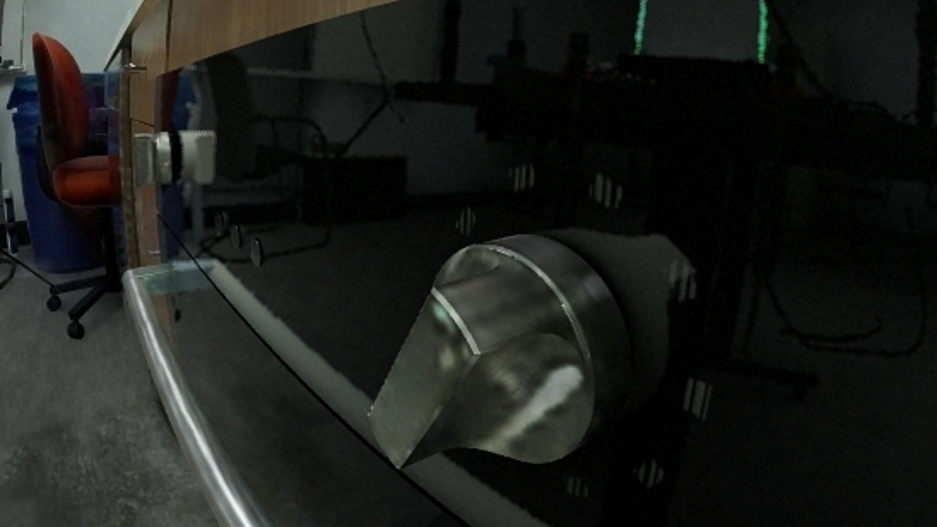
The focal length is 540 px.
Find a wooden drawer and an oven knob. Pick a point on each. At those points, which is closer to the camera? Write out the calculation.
Wooden drawer: pixel (149, 67), depth ≈ 54.7 cm
Oven knob: pixel (561, 380), depth ≈ 7.4 cm
Comparison: 7.4 < 54.7
Closer: oven knob
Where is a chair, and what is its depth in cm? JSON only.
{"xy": [86, 178], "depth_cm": 121.5}
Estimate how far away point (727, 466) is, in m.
0.070
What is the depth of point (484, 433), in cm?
8.5
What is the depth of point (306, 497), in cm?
19.9
